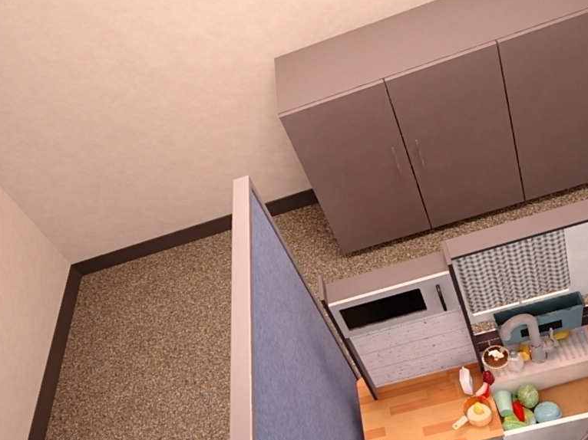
How far off is the microwave door @ (417, 300) from whoever took this picture in m?
=> around 1.78 metres
What's the depth of the orange container @ (483, 418) in this frame in m?
=> around 1.93 metres
Please tell me the depth of the tap spout @ (533, 329) as seen from the camera. Use m.
=> around 1.88 metres
What's the distance to point (549, 176) from the camera position in m?
=> around 2.97 metres
Determine whether point (388, 357) or point (450, 240) is closer to the camera.
=> point (450, 240)
Compared with point (310, 271), is point (378, 398) closer to the camera?
=> yep
